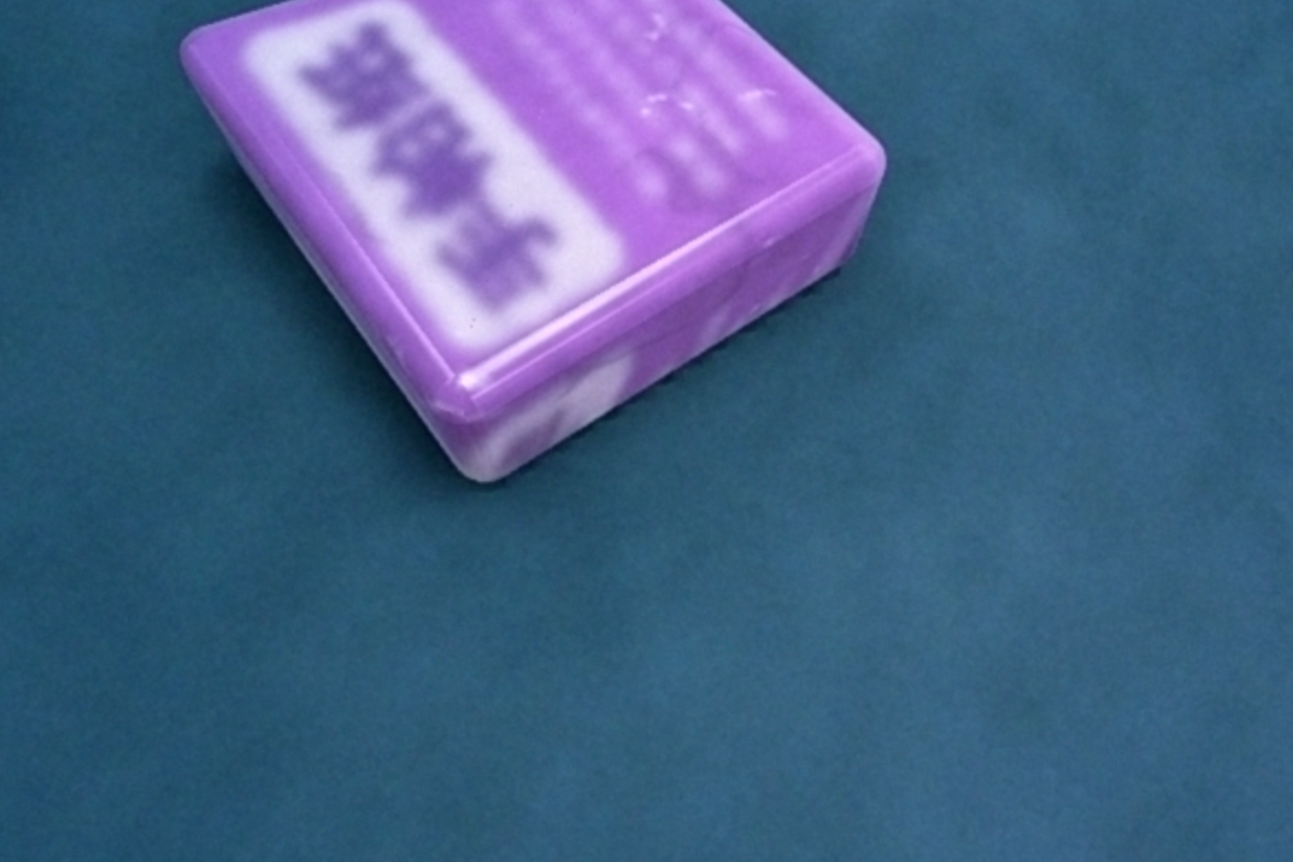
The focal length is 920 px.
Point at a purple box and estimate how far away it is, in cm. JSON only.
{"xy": [575, 253], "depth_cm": 11.1}
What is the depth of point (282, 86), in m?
0.115
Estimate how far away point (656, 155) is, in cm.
11.9
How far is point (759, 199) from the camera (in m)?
0.118
